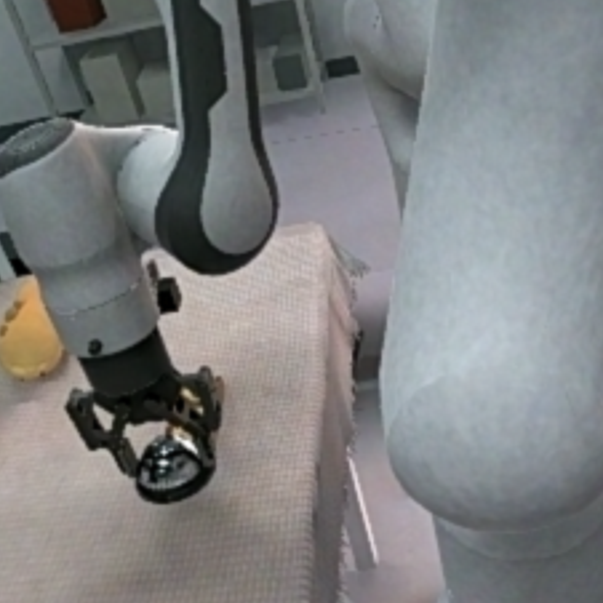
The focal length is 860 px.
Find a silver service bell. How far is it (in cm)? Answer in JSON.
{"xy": [161, 481], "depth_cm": 82.2}
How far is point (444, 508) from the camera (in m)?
0.352
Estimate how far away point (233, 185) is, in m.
0.636
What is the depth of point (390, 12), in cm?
75.5
